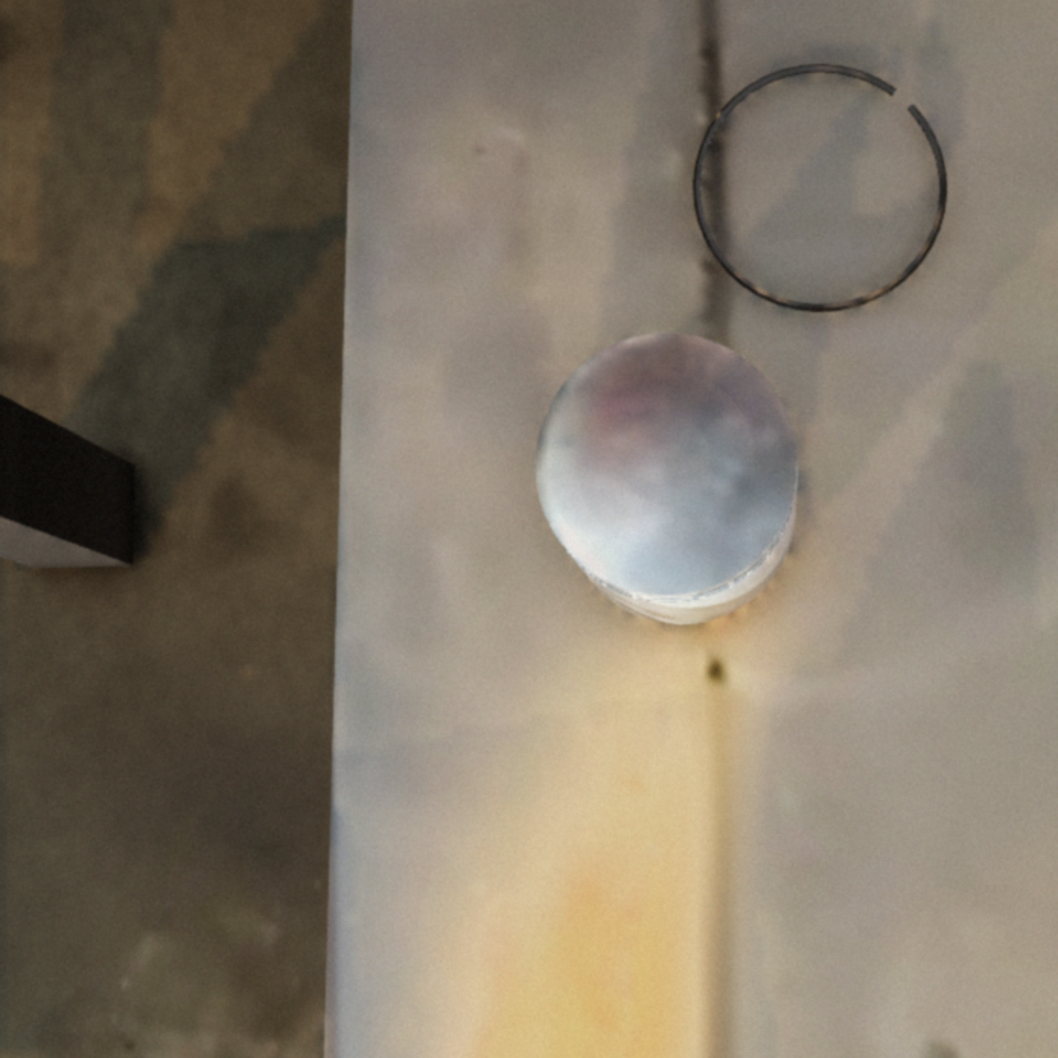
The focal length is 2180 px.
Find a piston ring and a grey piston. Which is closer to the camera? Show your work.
Piston ring: at (725, 265), depth ≈ 51.1 cm
Grey piston: at (670, 420), depth ≈ 43.5 cm
Comparison: 43.5 < 51.1
Closer to the camera: grey piston
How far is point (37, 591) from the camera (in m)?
1.091
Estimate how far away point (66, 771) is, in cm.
107.9
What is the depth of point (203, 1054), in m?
1.057
